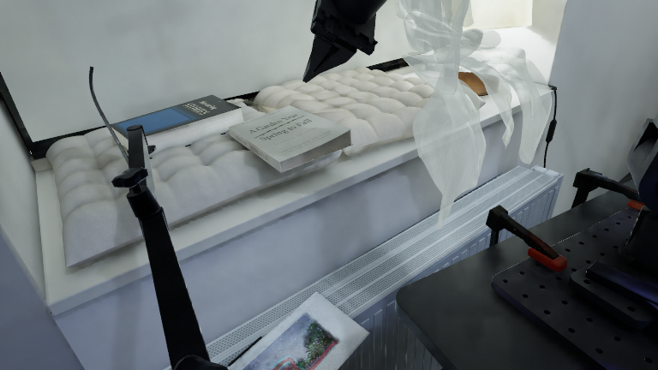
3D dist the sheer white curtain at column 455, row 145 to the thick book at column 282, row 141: 15.2 inches
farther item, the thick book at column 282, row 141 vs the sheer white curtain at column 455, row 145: the sheer white curtain
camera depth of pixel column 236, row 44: 36.0 inches
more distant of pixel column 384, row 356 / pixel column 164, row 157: pixel column 384, row 356
